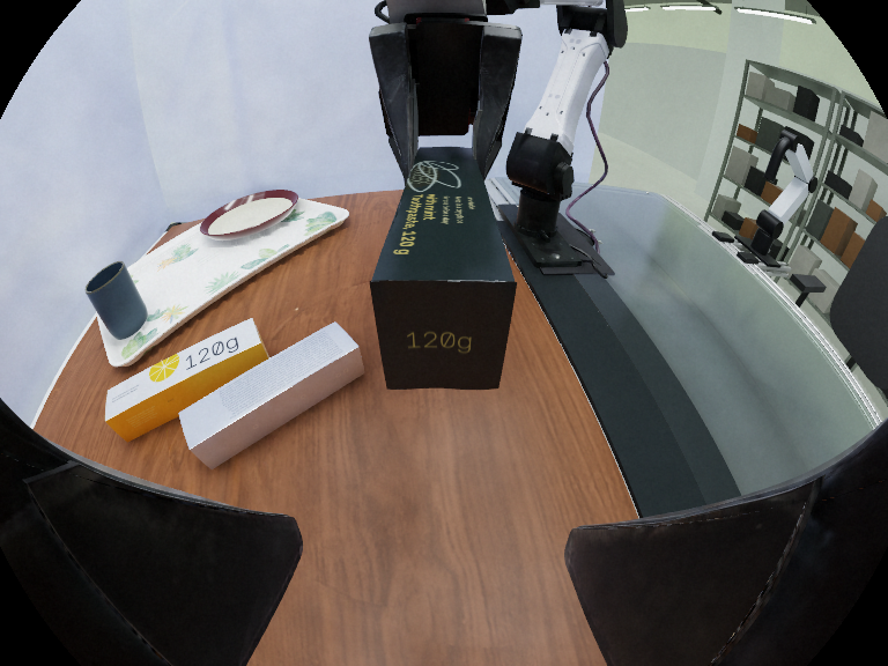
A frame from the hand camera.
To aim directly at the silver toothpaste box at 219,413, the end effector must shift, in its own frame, down.
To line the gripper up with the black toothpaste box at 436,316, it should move 3 mm to the right and 46 mm up.
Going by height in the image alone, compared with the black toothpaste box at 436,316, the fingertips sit lower.
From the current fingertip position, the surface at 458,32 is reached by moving 14 mm to the right, 203 mm up and 106 mm forward.
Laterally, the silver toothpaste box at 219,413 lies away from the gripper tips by 172 mm to the left.
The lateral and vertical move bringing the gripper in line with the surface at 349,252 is 130 mm to the left and 89 mm up.
